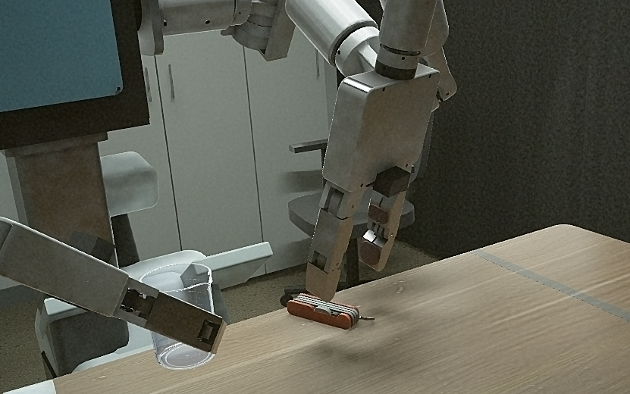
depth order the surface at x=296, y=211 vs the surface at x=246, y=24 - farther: The surface at x=296, y=211
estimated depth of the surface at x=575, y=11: 8 ft
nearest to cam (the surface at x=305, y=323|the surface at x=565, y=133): The surface at x=305, y=323
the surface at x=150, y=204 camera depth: 4 ft
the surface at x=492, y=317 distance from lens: 3 ft
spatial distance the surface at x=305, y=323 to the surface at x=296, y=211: 6 ft
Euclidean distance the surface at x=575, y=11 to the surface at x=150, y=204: 6 ft
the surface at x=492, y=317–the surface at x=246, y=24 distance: 2 ft
